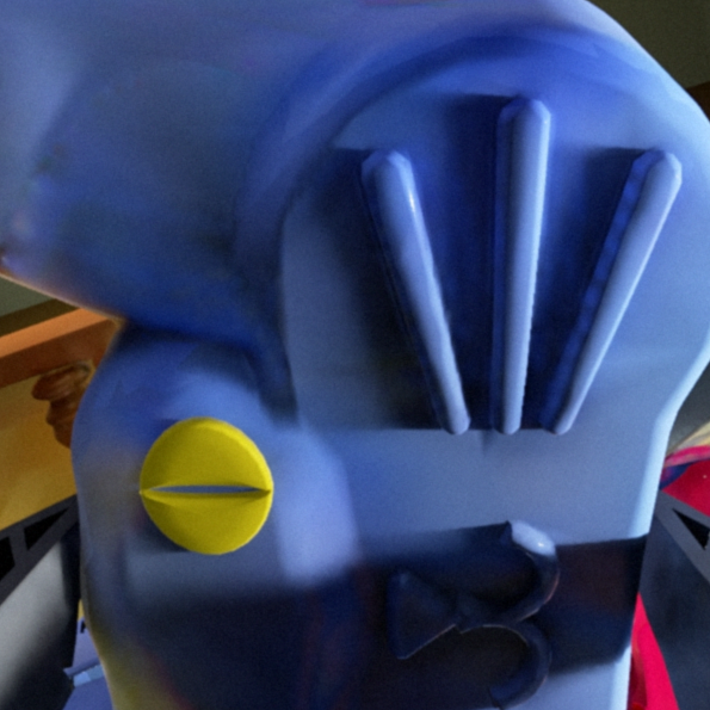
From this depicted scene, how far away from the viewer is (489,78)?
0.239 feet

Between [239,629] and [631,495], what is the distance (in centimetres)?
4.0

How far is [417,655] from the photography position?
0.104m

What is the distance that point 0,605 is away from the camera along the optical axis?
0.276 ft

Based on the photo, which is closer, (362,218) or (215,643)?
(362,218)

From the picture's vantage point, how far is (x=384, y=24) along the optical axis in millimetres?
82

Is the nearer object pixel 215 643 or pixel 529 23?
pixel 529 23

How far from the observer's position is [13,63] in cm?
8.0

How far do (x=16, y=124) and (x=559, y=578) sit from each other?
0.066 metres

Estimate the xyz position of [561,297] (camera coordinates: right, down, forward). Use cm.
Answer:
(1.7, -0.5, 8.1)

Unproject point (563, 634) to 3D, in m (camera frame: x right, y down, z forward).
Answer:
(0.022, 0.029, 0.103)

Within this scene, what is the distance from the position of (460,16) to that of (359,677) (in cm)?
6.8

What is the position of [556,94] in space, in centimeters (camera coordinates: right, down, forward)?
(1.5, -2.0, 7.3)

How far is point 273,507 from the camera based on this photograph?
0.091 metres

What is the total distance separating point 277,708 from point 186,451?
0.033 metres

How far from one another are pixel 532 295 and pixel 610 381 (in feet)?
0.039

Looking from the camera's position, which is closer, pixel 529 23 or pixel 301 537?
pixel 529 23

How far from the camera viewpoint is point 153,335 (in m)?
0.091

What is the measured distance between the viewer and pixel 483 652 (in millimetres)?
104

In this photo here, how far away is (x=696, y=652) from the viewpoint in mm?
89
